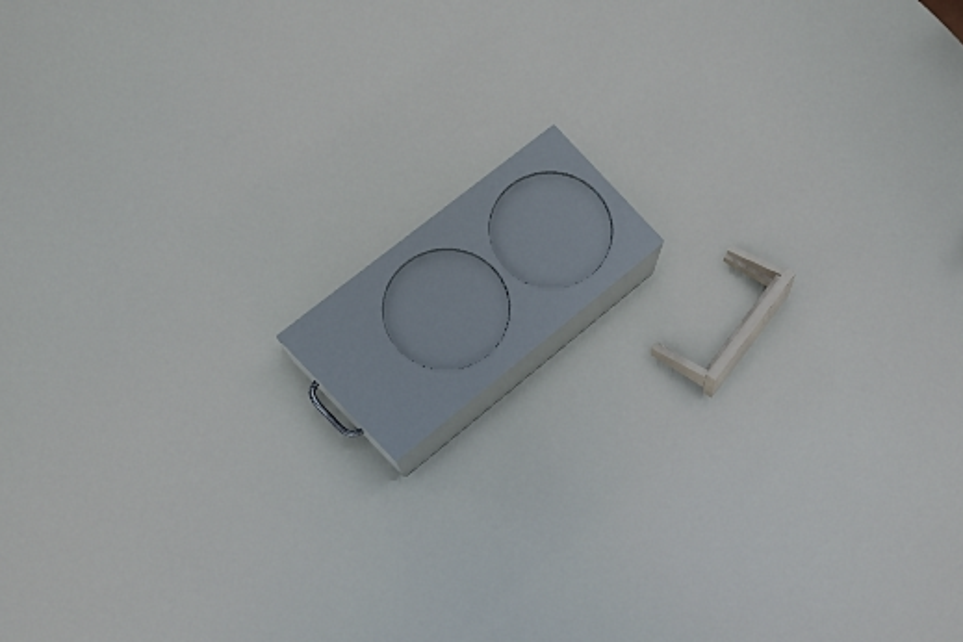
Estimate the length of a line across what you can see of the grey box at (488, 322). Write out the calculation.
Real size ≈ 13.0 cm
Endpoints: (413, 231), (530, 373)
Apparent size = √((530 − 413)² + (373 − 231)²) = 184 px
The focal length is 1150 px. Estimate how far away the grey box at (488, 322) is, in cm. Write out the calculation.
Depth = focal length × real size ÷ apparent size = 1150 × 13.0 ÷ 184 = 81.2 cm
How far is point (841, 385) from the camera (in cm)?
88.0
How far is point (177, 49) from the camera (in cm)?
90.5
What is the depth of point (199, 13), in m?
0.91
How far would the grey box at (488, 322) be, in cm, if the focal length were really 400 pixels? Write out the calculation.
Depth = focal length × real size ÷ apparent size = 400 × 13.0 ÷ 184 = 28.3 cm
